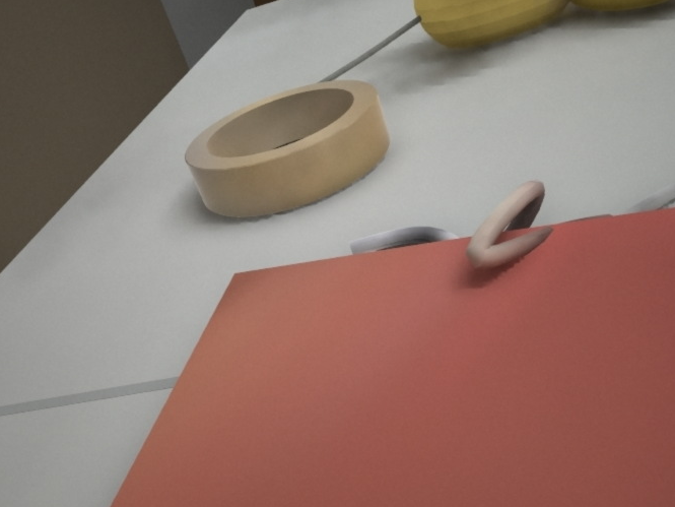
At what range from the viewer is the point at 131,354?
0.235 metres

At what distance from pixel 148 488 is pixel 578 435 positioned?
0.311 ft

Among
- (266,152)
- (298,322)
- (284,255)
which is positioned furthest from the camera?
(266,152)

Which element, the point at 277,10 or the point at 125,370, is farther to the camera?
the point at 277,10

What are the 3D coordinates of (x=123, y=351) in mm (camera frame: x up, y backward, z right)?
(-35, -239, -77)

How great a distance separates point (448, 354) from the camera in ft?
0.527

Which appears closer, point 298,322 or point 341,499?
point 341,499

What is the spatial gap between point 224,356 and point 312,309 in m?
0.028

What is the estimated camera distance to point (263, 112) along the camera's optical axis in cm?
36.1

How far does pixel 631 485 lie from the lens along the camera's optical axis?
4.69 inches

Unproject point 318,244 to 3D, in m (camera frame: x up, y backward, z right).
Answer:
(0.004, -0.263, -0.008)

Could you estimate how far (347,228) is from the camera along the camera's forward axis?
0.877 feet

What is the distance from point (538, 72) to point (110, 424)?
26.8 centimetres

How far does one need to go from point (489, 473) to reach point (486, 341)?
3.8cm

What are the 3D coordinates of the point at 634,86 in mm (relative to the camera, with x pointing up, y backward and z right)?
(73, -299, 130)

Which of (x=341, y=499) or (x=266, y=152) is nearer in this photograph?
(x=341, y=499)

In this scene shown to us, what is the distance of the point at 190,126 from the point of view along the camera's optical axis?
1.523 ft

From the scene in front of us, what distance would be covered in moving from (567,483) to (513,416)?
0.063ft

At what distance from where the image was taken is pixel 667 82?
0.293 meters

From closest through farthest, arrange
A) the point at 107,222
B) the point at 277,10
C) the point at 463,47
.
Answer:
the point at 107,222, the point at 463,47, the point at 277,10

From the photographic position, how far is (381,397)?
0.155 meters

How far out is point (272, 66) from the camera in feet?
1.775

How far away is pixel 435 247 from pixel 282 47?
43.6cm
